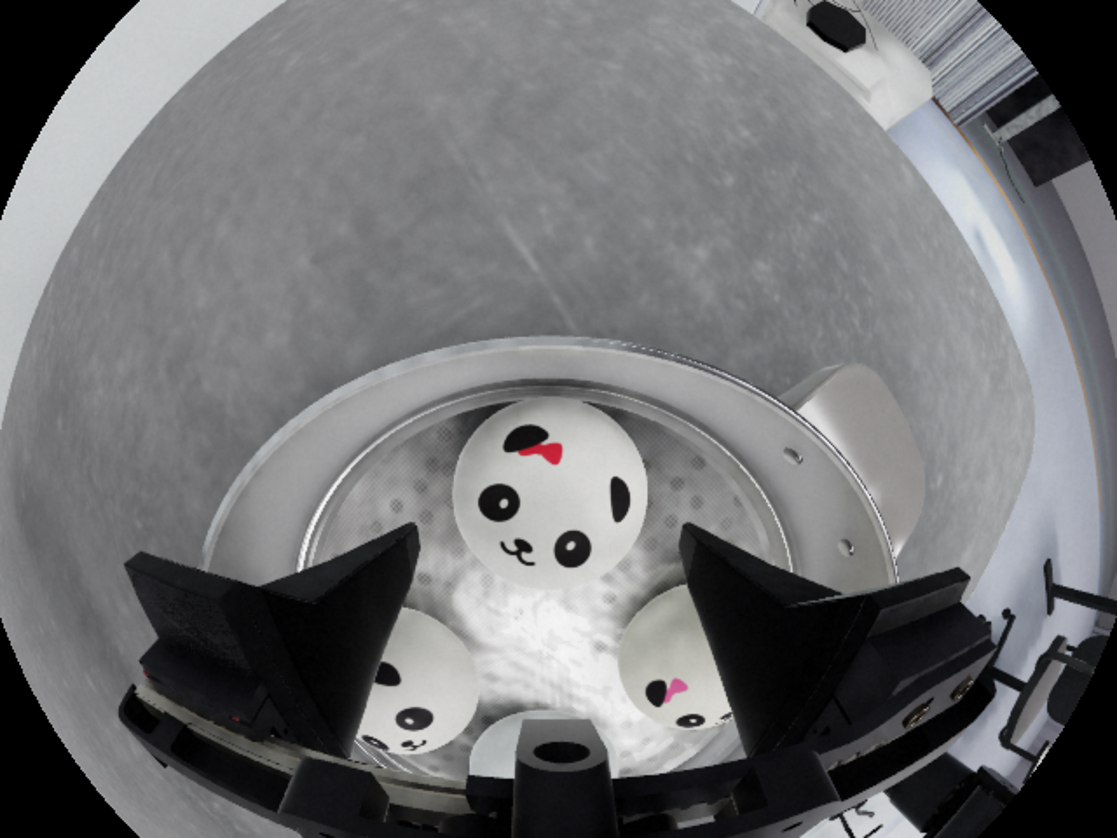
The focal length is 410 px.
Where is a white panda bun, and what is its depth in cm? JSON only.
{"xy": [571, 486], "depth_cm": 11.5}
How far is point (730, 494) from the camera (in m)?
0.165
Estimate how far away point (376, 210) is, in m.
0.168
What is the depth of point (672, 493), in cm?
16.5
